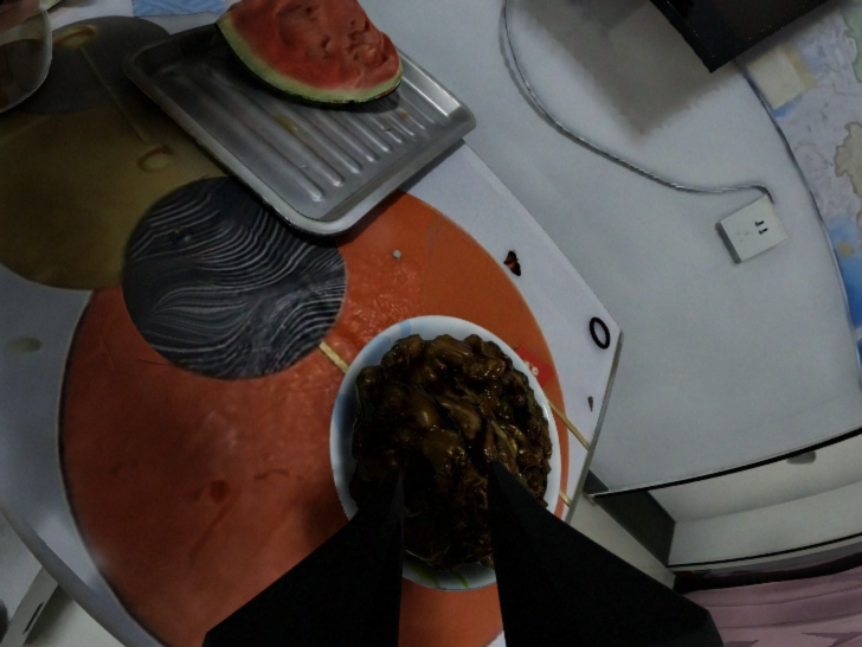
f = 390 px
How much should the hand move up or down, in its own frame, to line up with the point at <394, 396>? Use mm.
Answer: Down by 30mm.
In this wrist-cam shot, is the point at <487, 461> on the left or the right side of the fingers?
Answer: Right.
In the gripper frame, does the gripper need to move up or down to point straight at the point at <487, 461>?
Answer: Down.
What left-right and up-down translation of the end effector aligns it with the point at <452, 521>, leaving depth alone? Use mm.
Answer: Right by 5mm / down by 94mm.
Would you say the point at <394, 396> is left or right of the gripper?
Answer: Left.
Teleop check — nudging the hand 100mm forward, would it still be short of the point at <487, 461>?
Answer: No.
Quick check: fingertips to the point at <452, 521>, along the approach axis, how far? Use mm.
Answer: Around 61mm.
